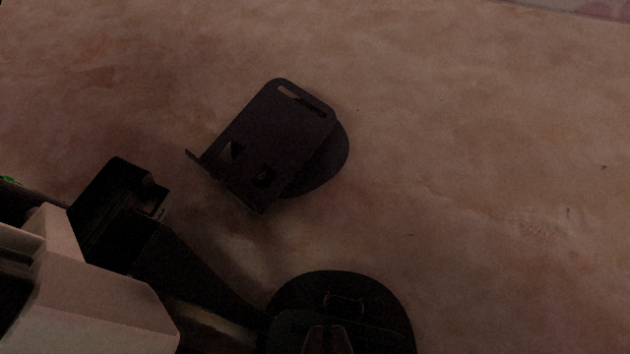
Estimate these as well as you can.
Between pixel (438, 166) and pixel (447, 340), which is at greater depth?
pixel (438, 166)
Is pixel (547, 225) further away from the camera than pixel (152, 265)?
yes
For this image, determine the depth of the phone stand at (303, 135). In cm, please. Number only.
16.8
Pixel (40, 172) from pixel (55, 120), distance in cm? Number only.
5.0
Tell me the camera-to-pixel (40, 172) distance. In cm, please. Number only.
19.7
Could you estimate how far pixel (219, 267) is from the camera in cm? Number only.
16.1
